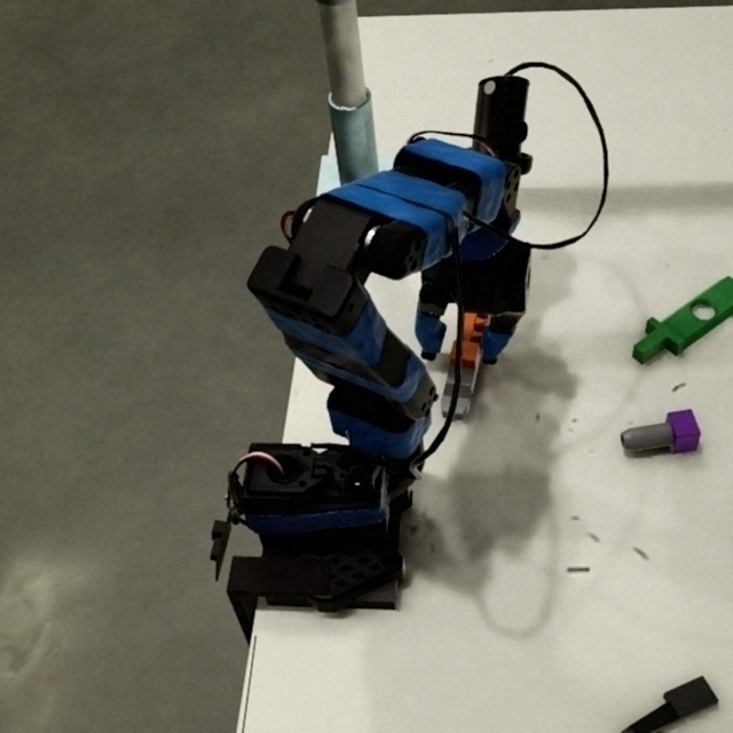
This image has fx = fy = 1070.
What depth does the camera see the green bar at x=676, y=332 at? (Unit: centimeters)
About 74.6 centimeters
Estimate the true distance between point x=171, y=549 and the wedge at x=679, y=701. (Unit: centimeters)
About 105.4 centimeters
What's the range from the camera to the bushing at x=678, y=427? (Unit: centimeters)
About 68.0 centimeters
Which of these is closer to the viewer: the wedge at x=679, y=701 or point x=356, y=133?
The wedge at x=679, y=701
How distant is point x=225, y=419 from point x=356, y=133? (Unit: centimeters)
About 93.7 centimeters
Please tell me the depth of point x=92, y=352 as seen from the camera. (Unit: centimeters)
About 178.3 centimeters
distance from camera to point x=225, y=419? (Unit: centimeters)
About 167.0 centimeters
Is the gap between the camera and point x=582, y=529 smaller than 100 centimeters? (yes/no)
Yes
